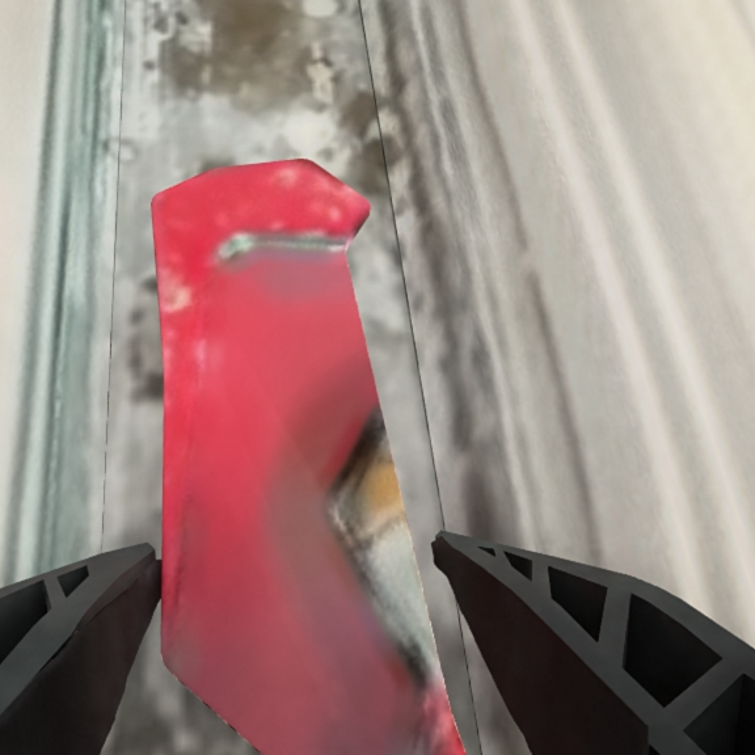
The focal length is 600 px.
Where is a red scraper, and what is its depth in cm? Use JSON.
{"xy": [311, 662], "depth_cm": 11.1}
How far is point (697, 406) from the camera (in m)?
0.143
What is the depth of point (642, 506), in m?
0.138
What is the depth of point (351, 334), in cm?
13.6
